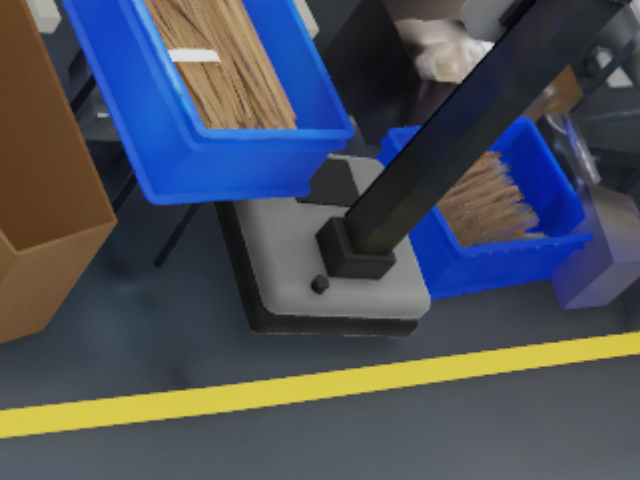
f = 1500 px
Question: So is the spot at 605,52 further from the camera than 10 ft, would you say? (Y/N)
Answer: Y

Question: The spot at 158,32 further away than the spot at 419,32? (Y/N)
Answer: N

Question: Compute the norm of the vector from the spot at 389,188 to the blue crate near 154,96. Round it.
Answer: approx. 2 ft

Question: Estimate the camera's range to the blue crate near 154,96. Round it.
Answer: approx. 10 ft

Question: Roughly how far is the spot at 443,140 from the spot at 439,257 in the actual scene? Round it.
Answer: approx. 2 ft

